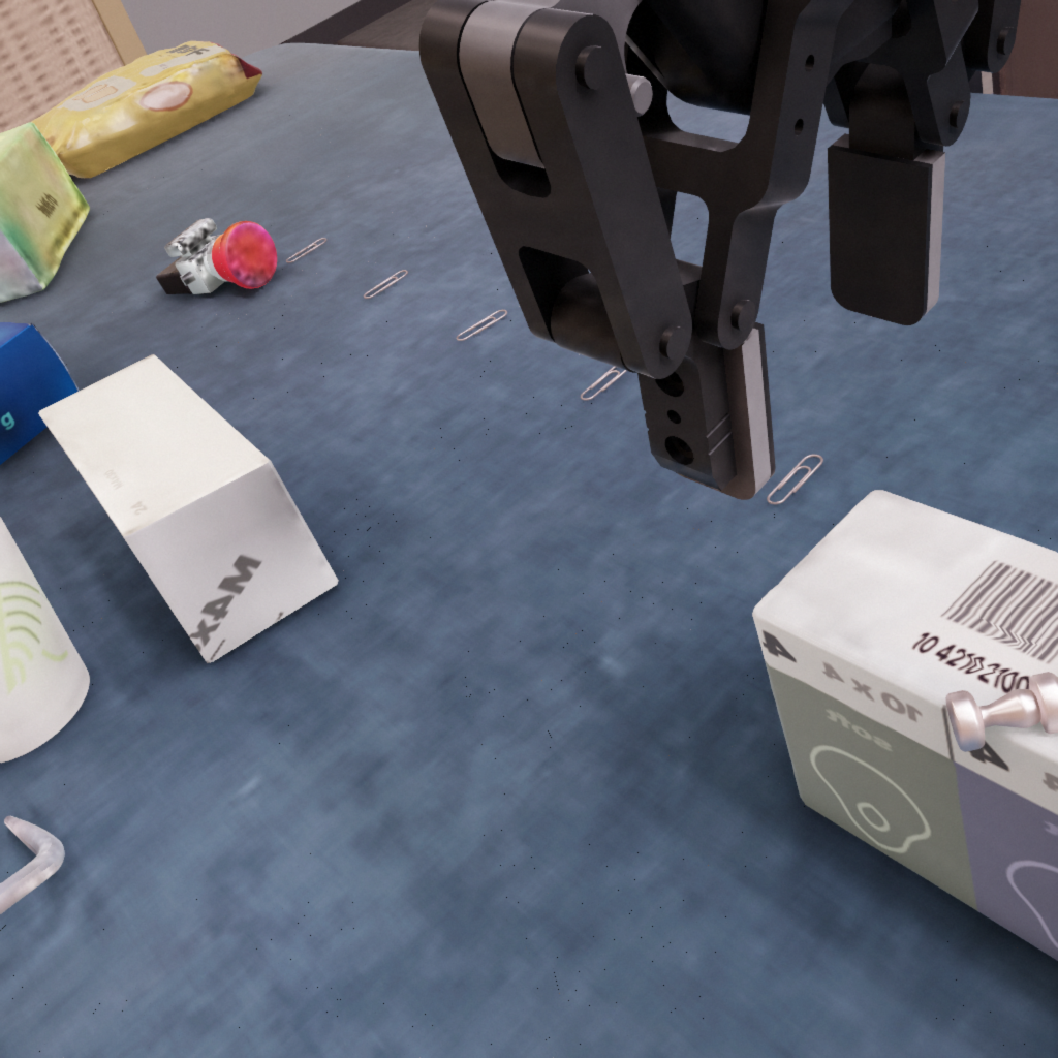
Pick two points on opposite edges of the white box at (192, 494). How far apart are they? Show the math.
Real span ≈ 5.5 cm
Edges: (125, 540), (258, 450)
Apparent span = √((258 − 125)² + (540 − 450)²) = 161 px
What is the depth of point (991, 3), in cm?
23.0
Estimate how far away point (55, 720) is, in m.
0.44
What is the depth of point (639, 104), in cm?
16.3
